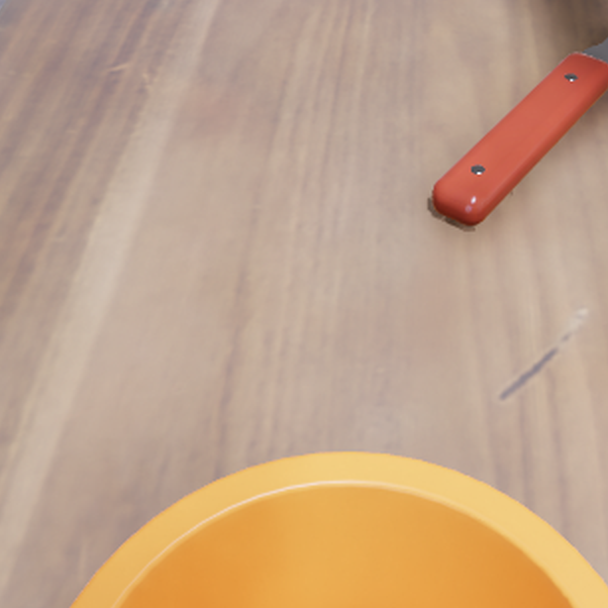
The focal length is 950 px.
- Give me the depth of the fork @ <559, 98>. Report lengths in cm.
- 29.0 centimeters
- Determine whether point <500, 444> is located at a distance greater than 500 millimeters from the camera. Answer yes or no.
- No
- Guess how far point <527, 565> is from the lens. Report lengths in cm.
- 10.2 centimeters
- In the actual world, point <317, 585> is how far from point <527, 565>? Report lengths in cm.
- 3.0 centimeters
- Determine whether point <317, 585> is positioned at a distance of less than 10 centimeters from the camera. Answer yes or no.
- No
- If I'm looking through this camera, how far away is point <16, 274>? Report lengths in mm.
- 267 millimeters
